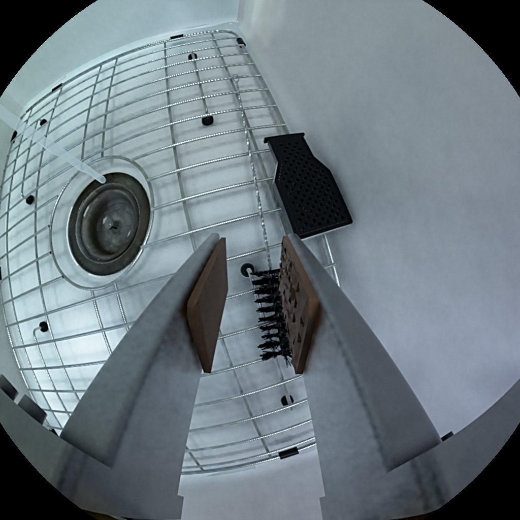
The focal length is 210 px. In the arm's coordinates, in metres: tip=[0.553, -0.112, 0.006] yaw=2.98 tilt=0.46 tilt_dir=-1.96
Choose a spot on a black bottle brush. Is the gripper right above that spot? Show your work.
Black bottle brush: pixel (271, 289)
Spot straight below the gripper: (242, 267)
Error right in the picture ≈ 0.019 m
Error up in the picture ≈ -0.015 m
Picture right, in the arm's axes = (cos(yaw), sin(yaw)) = (cos(2.98), sin(2.98)) = (-0.987, 0.161)
Picture up, in the arm's axes = (-sin(yaw), cos(yaw)) = (-0.161, -0.987)
Move = error right × picture right + error up × picture up = 0.019 × (-0.987, 0.161) + (-0.015) × (-0.161, -0.987) = (-0.016, 0.018) m
Goal = tip + move = (0.553, -0.112) + (-0.016, 0.018) = (0.537, -0.094) m
Length of the move = √((-0.016)² + 0.018²) = 0.024 m
Lined up (within 0.02 m)? 0.024 ≥ 0.02, so no
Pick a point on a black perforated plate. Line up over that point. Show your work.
Black perforated plate: pixel (293, 181)
Spot straight below the gripper: (242, 267)
Error right in the picture ≈ 0.037 m
Error up in the picture ≈ 0.068 m
Picture right, in the arm's axes = (cos(yaw), sin(yaw)) = (cos(2.98), sin(2.98)) = (-0.987, 0.161)
Picture up, in the arm's axes = (-sin(yaw), cos(yaw)) = (-0.161, -0.987)
Move = error right × picture right + error up × picture up = 0.037 × (-0.987, 0.161) + 0.068 × (-0.161, -0.987) = (-0.047, -0.061) m
Goal = tip + move = (0.553, -0.112) + (-0.047, -0.061) = (0.506, -0.173) m
Length of the move = √((-0.047)² + (-0.061)²) = 0.077 m
Lined up already (within 0.02 m)? 0.077 ≥ 0.02, so no
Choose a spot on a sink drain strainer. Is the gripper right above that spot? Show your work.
Sink drain strainer: pixel (116, 212)
Spot straight below the gripper: (242, 267)
Error right in the picture ≈ -0.144 m
Error up in the picture ≈ 0.060 m
Picture right, in the arm's axes = (cos(yaw), sin(yaw)) = (cos(2.98), sin(2.98)) = (-0.987, 0.161)
Picture up, in the arm's axes = (-sin(yaw), cos(yaw)) = (-0.161, -0.987)
Move = error right × picture right + error up × picture up = -0.144 × (-0.987, 0.161) + 0.060 × (-0.161, -0.987) = (0.132, -0.082) m
Goal = tip + move = (0.553, -0.112) + (0.132, -0.082) = (0.685, -0.194) m
Length of the move = √(0.132² + (-0.082)²) = 0.155 m
Lined up (within 0.02 m)? 0.155 ≥ 0.02, so no
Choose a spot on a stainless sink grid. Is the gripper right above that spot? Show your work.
Stainless sink grid: pixel (44, 328)
Spot straight below the gripper: (242, 267)
Error right in the picture ≈ -0.224 m
Error up in the picture ≈ -0.074 m
Picture right, in the arm's axes = (cos(yaw), sin(yaw)) = (cos(2.98), sin(2.98)) = (-0.987, 0.161)
Picture up, in the arm's axes = (-sin(yaw), cos(yaw)) = (-0.161, -0.987)
Move = error right × picture right + error up × picture up = -0.224 × (-0.987, 0.161) + (-0.074) × (-0.161, -0.987) = (0.233, 0.037) m
Goal = tip + move = (0.553, -0.112) + (0.233, 0.037) = (0.786, -0.075) m
Length of the move = √(0.233² + 0.037²) = 0.236 m
Lined up (within 0.02 m)? 0.236 ≥ 0.02, so no
